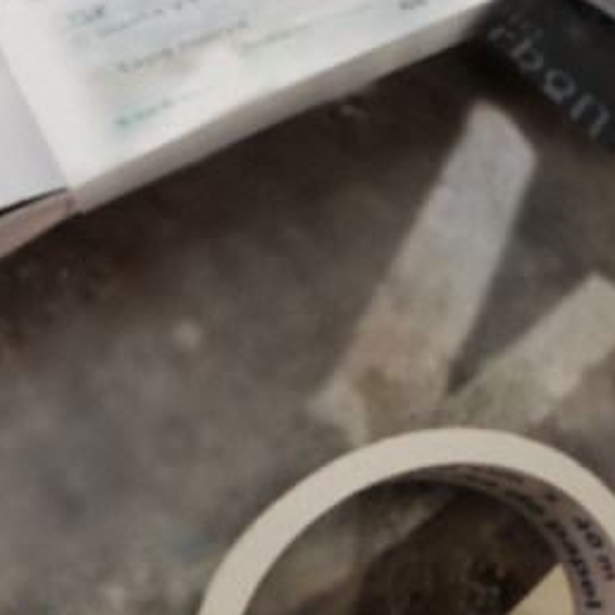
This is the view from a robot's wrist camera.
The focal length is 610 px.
Of the pair the spot at column 10, row 587 and the open white receipt book @ column 134, row 70, the one farther out is the open white receipt book @ column 134, row 70.
The spot at column 427, row 599 sits 12.6 cm from the camera.
From the lens, the spot at column 404, row 287 is about 15.6 cm away.
The z-distance from the camera to the spot at column 210, row 370 is 14.1 cm.
The distance between the lens and the spot at column 373, row 194 is 16.6 cm.
The spot at column 77, row 551 appears at a camera distance of 12.1 cm.
